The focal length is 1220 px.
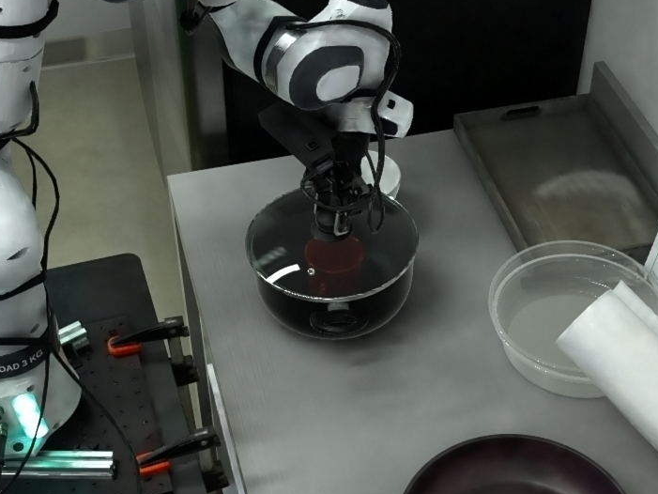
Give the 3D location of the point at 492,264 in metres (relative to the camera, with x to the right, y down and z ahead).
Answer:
(0.262, 0.028, 1.955)

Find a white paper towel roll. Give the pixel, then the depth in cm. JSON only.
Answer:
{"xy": [655, 374], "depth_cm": 157.9}

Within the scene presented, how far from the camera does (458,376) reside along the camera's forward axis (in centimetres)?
178.2

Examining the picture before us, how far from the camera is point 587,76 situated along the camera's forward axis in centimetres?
228.6

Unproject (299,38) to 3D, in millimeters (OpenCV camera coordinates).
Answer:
(-35, -249, 1476)

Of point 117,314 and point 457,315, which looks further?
point 457,315

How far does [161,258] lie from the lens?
3.314 metres

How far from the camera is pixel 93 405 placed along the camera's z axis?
159.1 centimetres

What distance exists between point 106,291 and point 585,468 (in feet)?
2.329

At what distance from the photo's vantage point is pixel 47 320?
140.6 cm

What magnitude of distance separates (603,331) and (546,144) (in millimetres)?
646

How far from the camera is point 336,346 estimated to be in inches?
72.04

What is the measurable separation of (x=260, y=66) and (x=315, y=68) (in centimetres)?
7.7

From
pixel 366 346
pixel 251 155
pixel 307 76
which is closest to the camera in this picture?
pixel 307 76

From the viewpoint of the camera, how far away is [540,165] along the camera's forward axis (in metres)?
2.130

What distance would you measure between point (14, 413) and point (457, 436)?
23.75 inches

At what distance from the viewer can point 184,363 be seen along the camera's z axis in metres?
1.705

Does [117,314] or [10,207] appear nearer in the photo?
[10,207]
